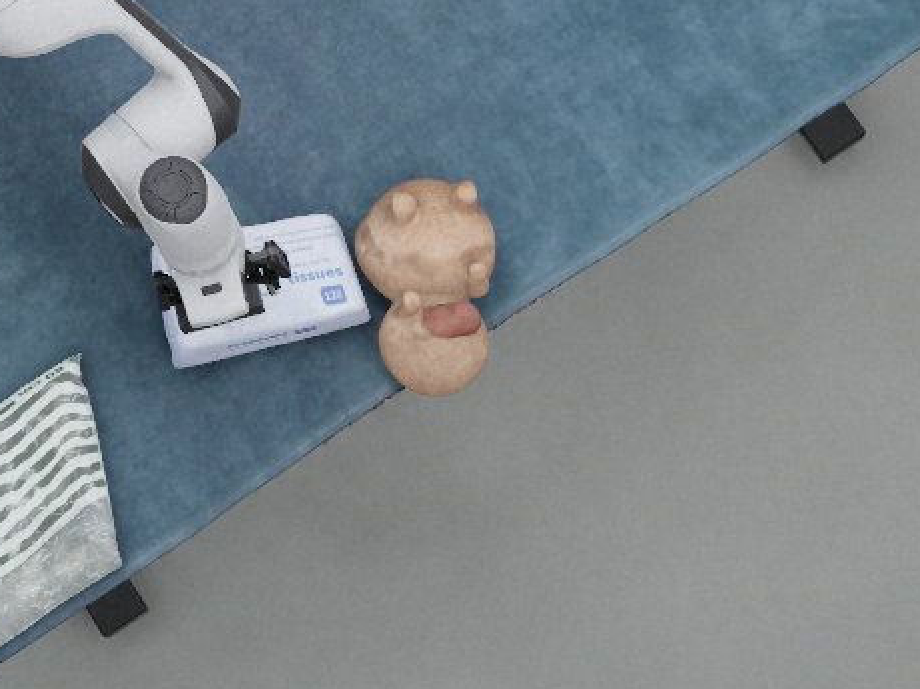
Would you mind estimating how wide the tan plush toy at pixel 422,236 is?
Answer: 12 cm
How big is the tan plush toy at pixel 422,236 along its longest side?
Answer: 24 cm
